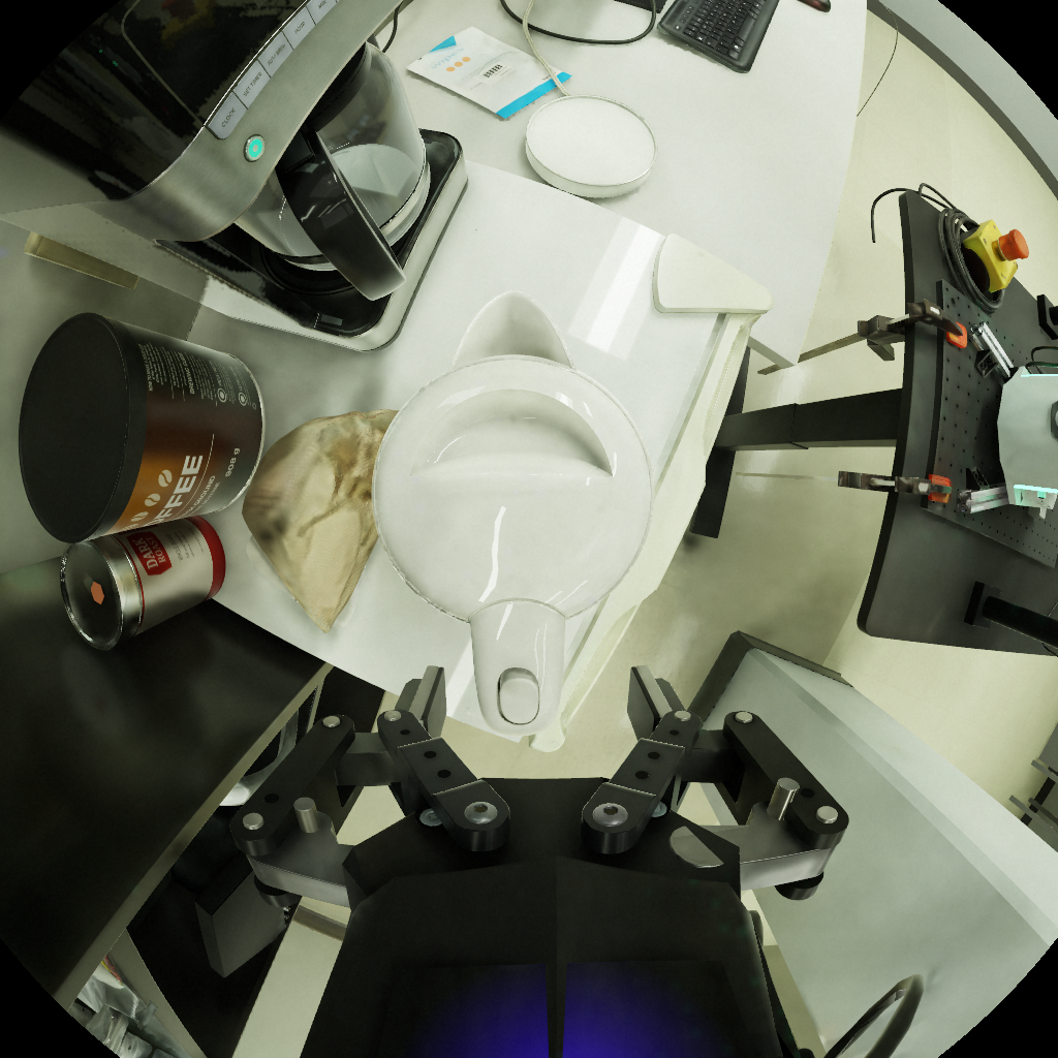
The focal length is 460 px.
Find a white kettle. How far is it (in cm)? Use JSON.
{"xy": [499, 545], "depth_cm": 15.8}
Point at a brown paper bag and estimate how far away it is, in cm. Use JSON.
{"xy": [296, 481], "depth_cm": 29.8}
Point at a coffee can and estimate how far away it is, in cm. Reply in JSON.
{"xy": [221, 447], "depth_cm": 29.9}
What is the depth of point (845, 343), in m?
0.51
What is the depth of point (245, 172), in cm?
11.0
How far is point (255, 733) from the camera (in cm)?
28.0
